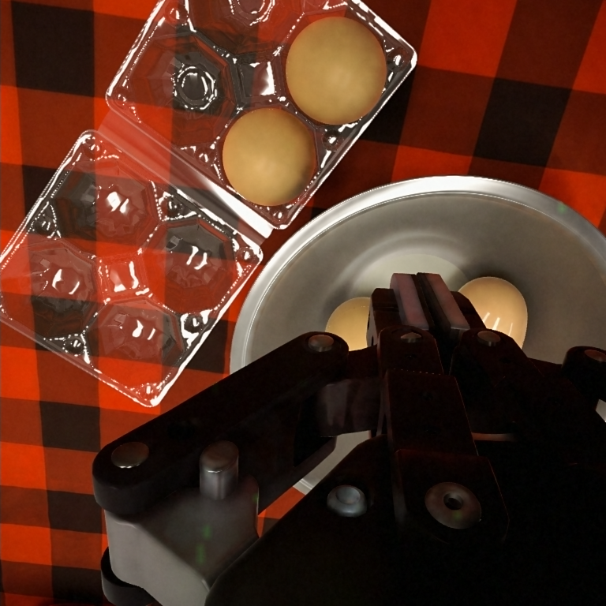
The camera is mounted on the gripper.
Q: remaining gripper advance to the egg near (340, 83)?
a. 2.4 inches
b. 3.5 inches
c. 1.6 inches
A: b
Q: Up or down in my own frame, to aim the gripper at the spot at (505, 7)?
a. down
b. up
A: b
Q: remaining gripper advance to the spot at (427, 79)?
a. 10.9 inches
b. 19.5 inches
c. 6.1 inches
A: c
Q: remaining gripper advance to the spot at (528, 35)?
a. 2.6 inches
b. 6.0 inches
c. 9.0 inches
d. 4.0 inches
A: b
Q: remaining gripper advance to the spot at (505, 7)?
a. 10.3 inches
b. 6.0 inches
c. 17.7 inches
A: b
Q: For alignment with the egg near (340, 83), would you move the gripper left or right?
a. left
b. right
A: a
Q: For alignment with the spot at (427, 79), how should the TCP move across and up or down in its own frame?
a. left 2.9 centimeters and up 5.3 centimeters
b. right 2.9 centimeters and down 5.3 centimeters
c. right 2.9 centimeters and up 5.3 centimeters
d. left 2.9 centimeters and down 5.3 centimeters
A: c
